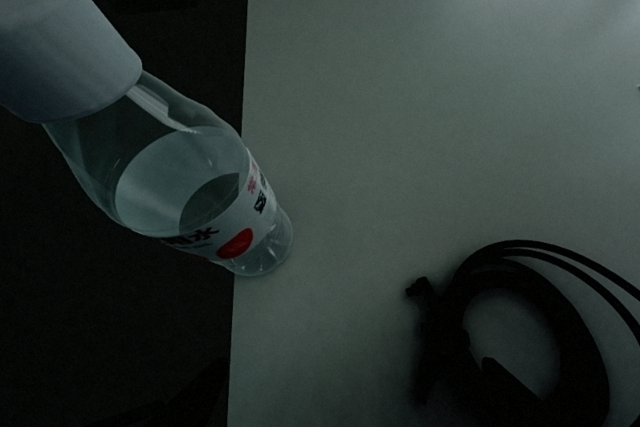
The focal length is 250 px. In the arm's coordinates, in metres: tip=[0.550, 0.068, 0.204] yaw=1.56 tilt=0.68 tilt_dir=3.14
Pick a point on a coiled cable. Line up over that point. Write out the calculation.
Coiled cable: at (470, 377)
Where the gripper would land: (352, 334)
Gap right in the picture ~ 0.068 m
Gap up in the picture ~ -0.020 m
Picture right, in the arm's axes = (cos(yaw), sin(yaw)) = (cos(1.56), sin(1.56)) = (0.011, 1.000)
Picture up, in the arm's axes = (-sin(yaw), cos(yaw)) = (-1.000, 0.011)
Move = gap right * picture right + gap up * picture up = 0.068 * (0.011, 1.000) + (-0.020) * (-1.000, 0.011) = (0.021, 0.068) m
New position = tip + move = (0.550, 0.068) + (0.021, 0.068) = (0.571, 0.136) m
Distance to move = sqrt(0.021**2 + 0.068**2) = 0.071 m
Lined up before moving (within 0.02 m)? 0.071 >= 0.02, so no
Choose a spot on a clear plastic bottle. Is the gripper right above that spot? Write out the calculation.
Clear plastic bottle: at (201, 172)
Where the gripper would land: (352, 334)
Gap right in the picture ~ -0.053 m
Gap up in the picture ~ 0.053 m
Picture right, in the arm's axes = (cos(yaw), sin(yaw)) = (cos(1.56), sin(1.56)) = (0.011, 1.000)
Picture up, in the arm's axes = (-sin(yaw), cos(yaw)) = (-1.000, 0.011)
Move = gap right * picture right + gap up * picture up = -0.053 * (0.011, 1.000) + 0.053 * (-1.000, 0.011) = (-0.054, -0.052) m
New position = tip + move = (0.550, 0.068) + (-0.054, -0.052) = (0.496, 0.016) m
Distance to move = sqrt((-0.054)**2 + (-0.052)**2) = 0.075 m
Lined up (within 0.02 m)? 0.075 >= 0.02, so no
